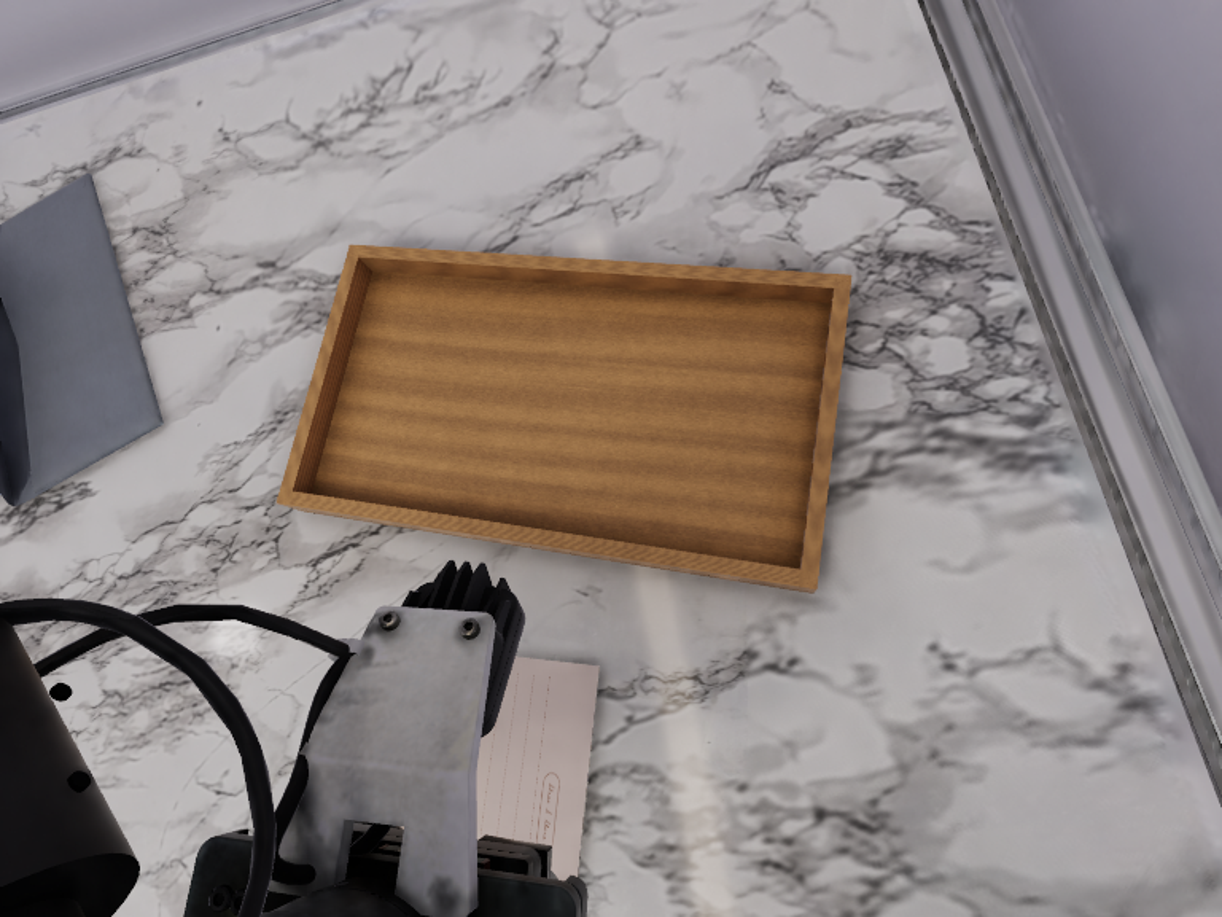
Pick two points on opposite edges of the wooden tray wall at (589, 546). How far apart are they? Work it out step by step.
True size ≈ 27.4 cm
Edge pixels: (288, 500), (800, 579)
Apparent size = √((800 − 288)² + (579 − 500)²) = 518 px
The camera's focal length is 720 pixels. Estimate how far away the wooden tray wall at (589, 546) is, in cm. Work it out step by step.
Depth = focal length × true size / apparent size = 720 × 27.4 / 518 = 38.1 cm
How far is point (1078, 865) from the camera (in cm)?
30.7
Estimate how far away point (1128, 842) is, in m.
0.31
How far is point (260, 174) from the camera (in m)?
0.50
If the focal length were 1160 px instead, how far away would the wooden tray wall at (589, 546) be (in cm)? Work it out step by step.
Depth = focal length × true size / apparent size = 1160 × 27.4 / 518 = 61.4 cm
